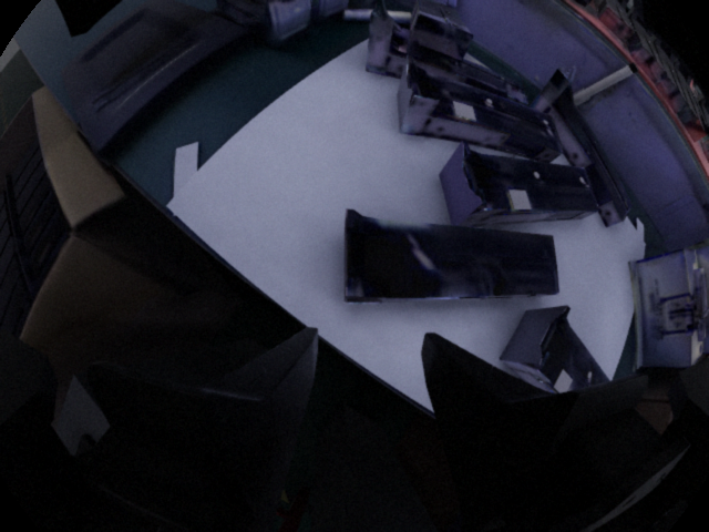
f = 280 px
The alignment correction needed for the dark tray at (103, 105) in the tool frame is 26 centimeters left and 17 centimeters up.
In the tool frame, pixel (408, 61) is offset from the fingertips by 3 centimeters right, 16 centimeters up and 11 centimeters forward.
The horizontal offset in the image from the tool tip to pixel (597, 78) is 26 centimeters right.
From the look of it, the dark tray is 17 centimeters from the camera.
